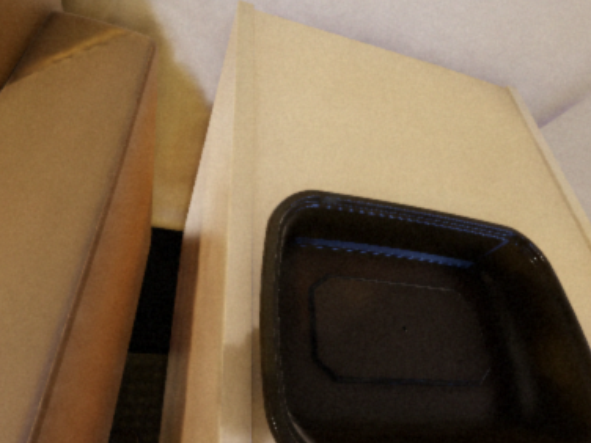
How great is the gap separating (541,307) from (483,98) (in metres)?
0.288

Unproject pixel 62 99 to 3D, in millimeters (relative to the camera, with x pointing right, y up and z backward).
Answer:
(-197, 102, -256)

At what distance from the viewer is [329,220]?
225mm

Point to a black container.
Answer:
(486, 387)

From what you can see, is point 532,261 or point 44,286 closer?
point 44,286

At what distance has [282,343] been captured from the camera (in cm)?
20.4

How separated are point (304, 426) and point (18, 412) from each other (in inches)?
6.06

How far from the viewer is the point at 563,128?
52.1 cm

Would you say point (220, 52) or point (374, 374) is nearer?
point (374, 374)

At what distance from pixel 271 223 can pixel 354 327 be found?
92mm

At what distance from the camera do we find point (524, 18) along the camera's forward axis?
1.262 feet

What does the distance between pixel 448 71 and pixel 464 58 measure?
21 mm

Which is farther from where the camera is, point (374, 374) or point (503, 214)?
point (503, 214)

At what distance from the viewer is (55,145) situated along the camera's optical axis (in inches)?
9.37

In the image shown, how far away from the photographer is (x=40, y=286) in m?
0.198

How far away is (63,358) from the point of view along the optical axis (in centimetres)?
19.8

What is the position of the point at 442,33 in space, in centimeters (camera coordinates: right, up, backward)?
(16.8, 22.1, -39.5)

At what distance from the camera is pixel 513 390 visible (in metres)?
0.255
